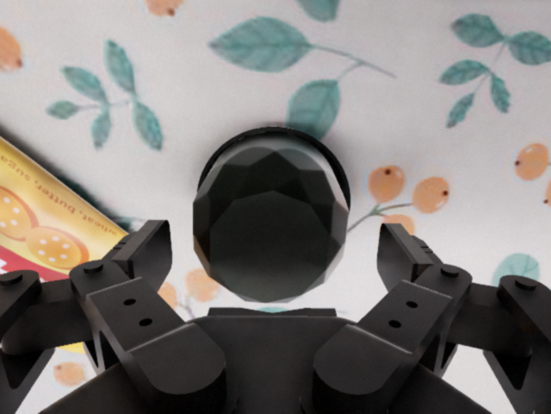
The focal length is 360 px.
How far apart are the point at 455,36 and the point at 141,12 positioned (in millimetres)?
159

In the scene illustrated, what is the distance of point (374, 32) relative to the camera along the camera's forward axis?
182 mm

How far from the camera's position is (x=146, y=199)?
0.213m

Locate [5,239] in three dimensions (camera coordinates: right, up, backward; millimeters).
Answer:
(-141, -17, -193)

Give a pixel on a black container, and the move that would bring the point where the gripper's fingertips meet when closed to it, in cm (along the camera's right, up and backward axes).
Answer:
(270, 253), offset (-0.2, -0.6, 0.7)

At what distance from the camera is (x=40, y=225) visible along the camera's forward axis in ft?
0.629

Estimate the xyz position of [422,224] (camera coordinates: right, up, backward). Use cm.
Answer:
(8.9, -1.1, -21.6)

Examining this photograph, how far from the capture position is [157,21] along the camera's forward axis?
0.182 metres

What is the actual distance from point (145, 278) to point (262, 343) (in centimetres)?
6.1

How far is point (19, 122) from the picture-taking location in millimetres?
199

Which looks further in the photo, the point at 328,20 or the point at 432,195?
the point at 432,195

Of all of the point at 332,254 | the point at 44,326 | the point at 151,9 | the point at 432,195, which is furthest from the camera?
the point at 432,195

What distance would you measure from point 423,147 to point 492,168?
0.043 meters

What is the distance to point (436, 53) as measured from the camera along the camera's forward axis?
0.185 metres

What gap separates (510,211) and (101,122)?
0.791ft

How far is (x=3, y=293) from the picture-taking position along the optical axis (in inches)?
3.58

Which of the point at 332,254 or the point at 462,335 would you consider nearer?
the point at 462,335

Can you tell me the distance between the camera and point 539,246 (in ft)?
0.715
